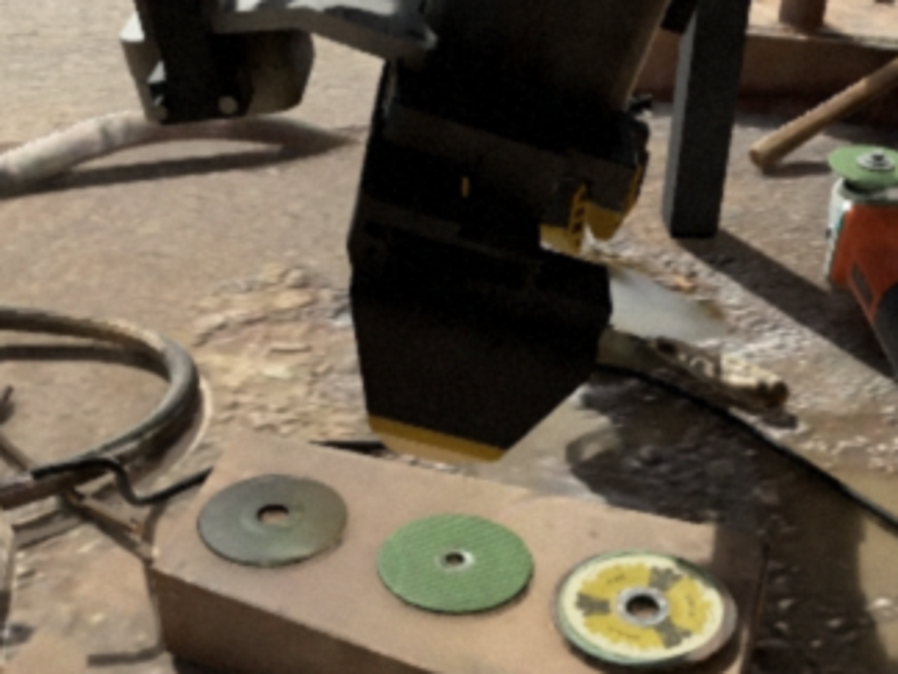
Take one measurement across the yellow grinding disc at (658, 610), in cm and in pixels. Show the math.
Actual span ≈ 8.6 cm
Edge pixels: (548, 610), (736, 610)
Span in pixels = 736 − 548 = 188 px
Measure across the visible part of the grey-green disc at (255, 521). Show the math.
Actual span ≈ 7.3 cm
Edge pixels: (197, 521), (346, 521)
Span in pixels = 346 − 197 = 149 px
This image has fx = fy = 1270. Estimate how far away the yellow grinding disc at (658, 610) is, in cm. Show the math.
Distance from the camera = focal length × actual span ÷ span in pixels = 1270 × 8.6 ÷ 188 = 58.1 cm
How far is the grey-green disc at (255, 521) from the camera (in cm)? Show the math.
Distance from the camera = focal length × actual span ÷ span in pixels = 1270 × 7.3 ÷ 149 = 62.2 cm
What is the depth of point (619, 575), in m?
0.605
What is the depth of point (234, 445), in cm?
69.0
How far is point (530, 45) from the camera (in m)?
0.297
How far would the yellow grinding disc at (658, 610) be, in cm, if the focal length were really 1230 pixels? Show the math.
Distance from the camera = focal length × actual span ÷ span in pixels = 1230 × 8.6 ÷ 188 = 56.3 cm
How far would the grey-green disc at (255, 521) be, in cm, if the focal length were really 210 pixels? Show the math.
Distance from the camera = focal length × actual span ÷ span in pixels = 210 × 7.3 ÷ 149 = 10.3 cm
